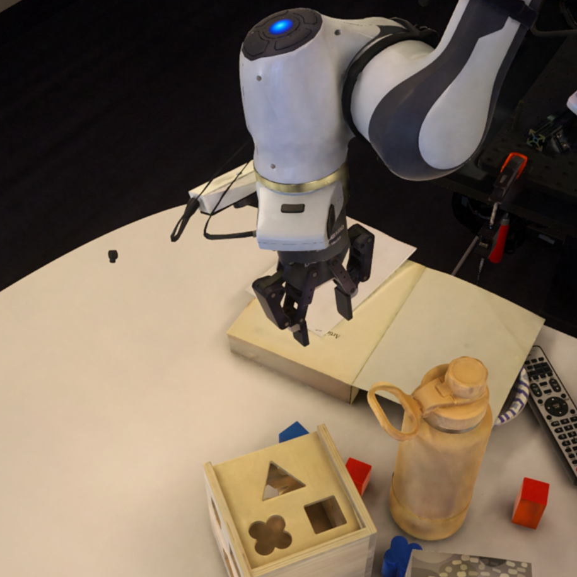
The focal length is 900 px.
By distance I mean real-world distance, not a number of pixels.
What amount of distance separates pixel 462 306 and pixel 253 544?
0.484 meters

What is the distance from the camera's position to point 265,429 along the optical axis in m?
1.138

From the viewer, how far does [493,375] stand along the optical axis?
3.746 feet

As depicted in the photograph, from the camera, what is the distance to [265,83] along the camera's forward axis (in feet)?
2.426

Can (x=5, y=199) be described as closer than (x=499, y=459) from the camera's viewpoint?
No

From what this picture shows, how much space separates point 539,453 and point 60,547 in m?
0.588

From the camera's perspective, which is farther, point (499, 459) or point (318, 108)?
point (499, 459)

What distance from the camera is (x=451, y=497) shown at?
962 mm

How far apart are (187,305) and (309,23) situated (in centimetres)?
61.7

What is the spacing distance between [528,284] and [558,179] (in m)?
1.144

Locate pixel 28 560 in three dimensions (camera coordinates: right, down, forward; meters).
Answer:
(-0.296, 0.310, 1.021)

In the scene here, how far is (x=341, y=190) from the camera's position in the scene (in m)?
0.820

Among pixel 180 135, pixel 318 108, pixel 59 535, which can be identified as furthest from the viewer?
pixel 180 135

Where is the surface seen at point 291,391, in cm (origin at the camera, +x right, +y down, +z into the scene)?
(0.3, 13.6, 117.8)

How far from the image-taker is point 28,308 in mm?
1280

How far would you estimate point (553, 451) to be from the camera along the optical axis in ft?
3.654

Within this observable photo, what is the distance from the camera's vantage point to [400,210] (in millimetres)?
2517
